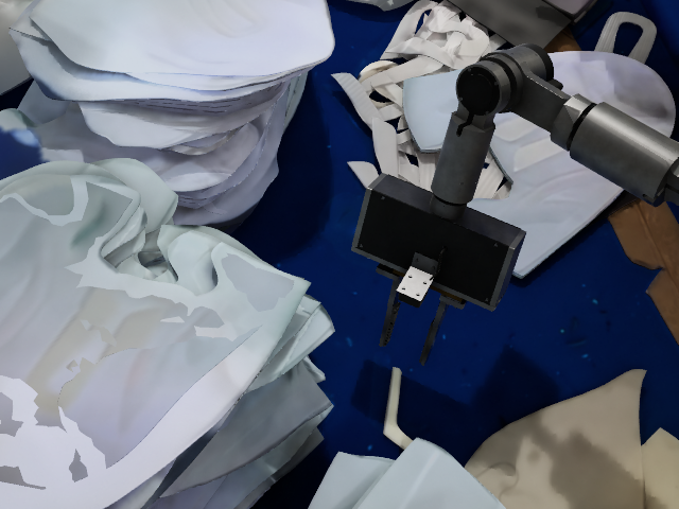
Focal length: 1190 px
From the viewpoint of this photo, the spot at pixel x=139, y=285 is 114cm away.
Of the spot at pixel x=219, y=365 and the spot at pixel x=275, y=213, the more remote from the camera is the spot at pixel x=275, y=213.
The range offset of the cream angled scrap at x=390, y=431 beyond the spot at pixel x=32, y=415 is 28cm.
The distance between the lens and the spot at pixel x=332, y=227 is 141cm.
The camera is separated from the spot at pixel x=649, y=291 by 135cm.
The z-distance from the camera to the spot at pixel x=178, y=282 is 118cm.
